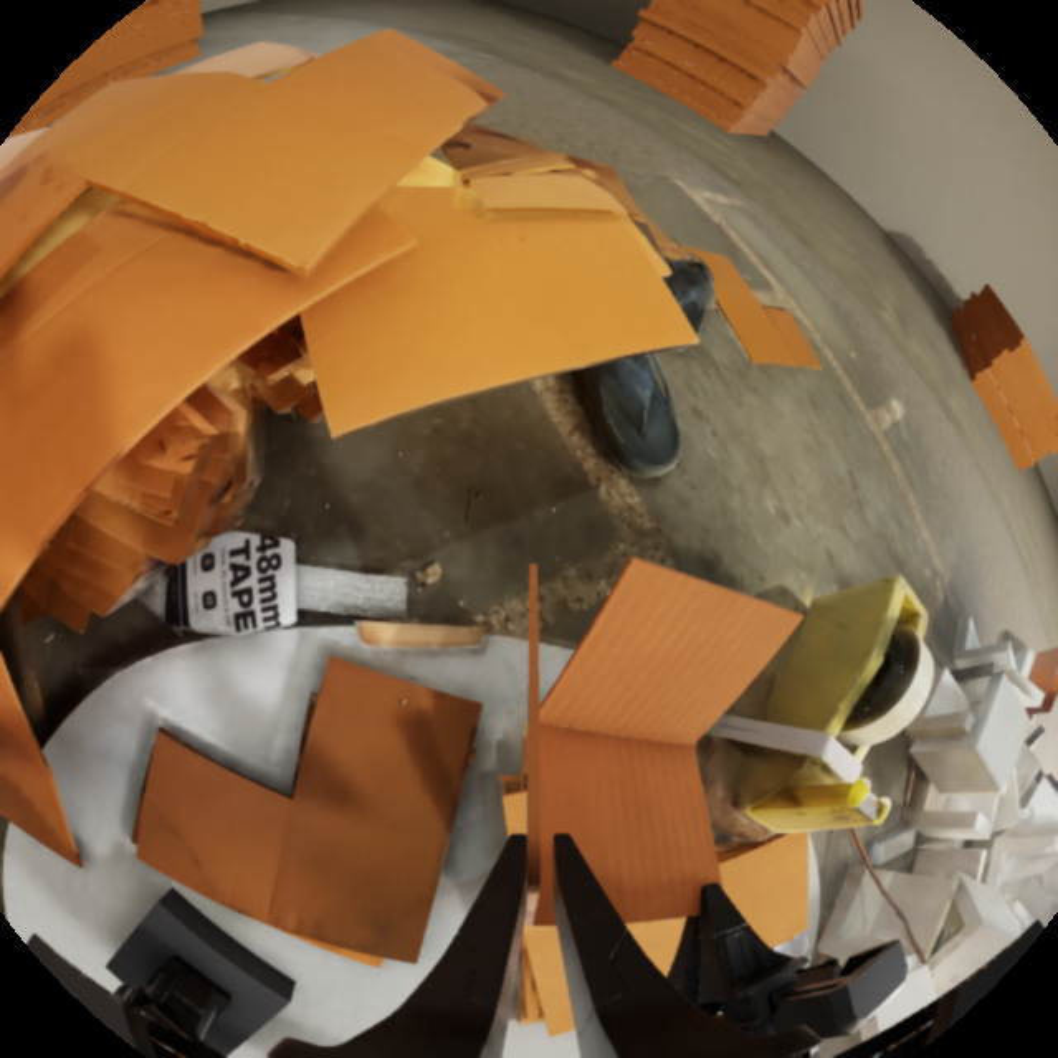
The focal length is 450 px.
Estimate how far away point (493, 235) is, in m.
0.333
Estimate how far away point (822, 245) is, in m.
1.233
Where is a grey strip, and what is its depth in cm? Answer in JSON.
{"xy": [324, 589], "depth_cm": 37.0}
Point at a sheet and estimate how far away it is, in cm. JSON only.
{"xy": [739, 305], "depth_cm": 75.7}
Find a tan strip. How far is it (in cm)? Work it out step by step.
Location: (463, 635)
Edges: (359, 633), (484, 633)
Apparent span = 484 - 359 = 125 px
True span ≈ 10.9 cm
Depth = focal length × true span / apparent span = 450 × 10.9 / 125 = 39.2 cm
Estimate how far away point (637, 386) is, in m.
0.542
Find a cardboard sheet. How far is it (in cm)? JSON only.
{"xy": [237, 151], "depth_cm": 18.1}
